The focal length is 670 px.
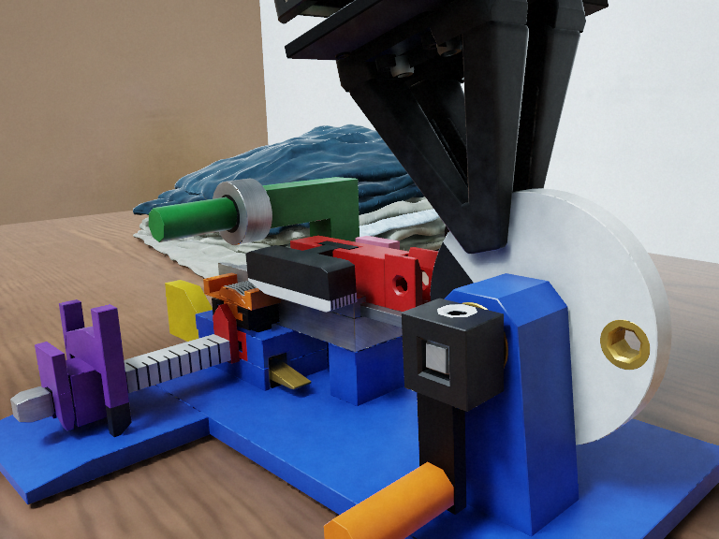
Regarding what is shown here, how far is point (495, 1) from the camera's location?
7.32 inches

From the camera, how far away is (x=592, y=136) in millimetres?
645

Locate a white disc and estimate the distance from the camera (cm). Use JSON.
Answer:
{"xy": [541, 239], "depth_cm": 21.0}

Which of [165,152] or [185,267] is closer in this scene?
[185,267]

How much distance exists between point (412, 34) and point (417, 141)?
3.6 cm

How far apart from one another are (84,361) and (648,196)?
51.3 centimetres

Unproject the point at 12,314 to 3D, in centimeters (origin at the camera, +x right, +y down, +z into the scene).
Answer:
(-24.9, 3.3, 48.1)

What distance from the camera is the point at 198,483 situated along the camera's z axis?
9.97 inches

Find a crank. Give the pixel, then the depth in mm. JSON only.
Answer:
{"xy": [475, 359], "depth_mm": 182}

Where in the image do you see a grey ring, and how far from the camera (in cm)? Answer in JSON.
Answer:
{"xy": [254, 227], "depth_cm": 30.6}

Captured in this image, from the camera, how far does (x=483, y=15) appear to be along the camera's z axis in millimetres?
186

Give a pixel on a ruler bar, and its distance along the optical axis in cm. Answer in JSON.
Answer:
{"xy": [210, 348], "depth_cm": 30.8}

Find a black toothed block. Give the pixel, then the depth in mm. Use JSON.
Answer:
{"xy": [323, 292], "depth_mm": 268}

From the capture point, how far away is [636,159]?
2.013ft

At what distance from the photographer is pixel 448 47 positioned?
8.03 inches

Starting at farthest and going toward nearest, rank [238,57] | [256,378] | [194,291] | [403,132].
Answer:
[238,57] > [194,291] > [256,378] > [403,132]

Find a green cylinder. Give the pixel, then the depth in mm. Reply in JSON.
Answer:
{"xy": [164, 222], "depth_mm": 283}

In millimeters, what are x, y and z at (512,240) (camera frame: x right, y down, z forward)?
(50, -9, 219)

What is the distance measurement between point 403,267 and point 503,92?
0.09m

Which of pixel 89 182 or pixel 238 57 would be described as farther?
pixel 238 57

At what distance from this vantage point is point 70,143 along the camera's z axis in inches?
36.86

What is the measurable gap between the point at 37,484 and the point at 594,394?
195 mm

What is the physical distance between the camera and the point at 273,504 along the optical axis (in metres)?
0.24
